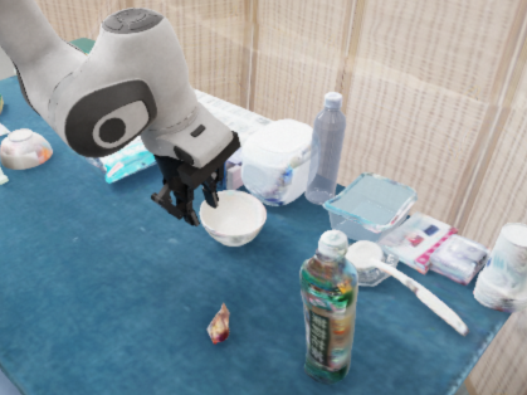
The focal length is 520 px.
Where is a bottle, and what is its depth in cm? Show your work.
Position in the image: (337, 301)
Edges: (304, 311), (355, 311)
Apparent span = 355 - 304 = 51 px
Physical span ~ 6.0 cm
Depth = focal length * physical span / apparent span = 520 * 6.0 / 51 = 61.2 cm
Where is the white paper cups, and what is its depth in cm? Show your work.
Position in the image: (517, 253)
Edges: (497, 310), (523, 224)
Apparent span = sqrt((523 - 497)**2 + (310 - 224)**2) = 90 px
Physical span ~ 13.5 cm
Depth = focal length * physical span / apparent span = 520 * 13.5 / 90 = 78.0 cm
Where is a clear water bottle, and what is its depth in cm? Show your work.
Position in the image: (326, 172)
Edges: (310, 149), (340, 153)
Apparent span = sqrt((340 - 310)**2 + (153 - 149)**2) = 30 px
Physical span ~ 5.3 cm
Depth = focal length * physical span / apparent span = 520 * 5.3 / 30 = 91.9 cm
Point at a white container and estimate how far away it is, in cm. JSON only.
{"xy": [289, 159], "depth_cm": 92.7}
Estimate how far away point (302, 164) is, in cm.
94.6
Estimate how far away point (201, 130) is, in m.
0.650
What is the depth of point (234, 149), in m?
0.688
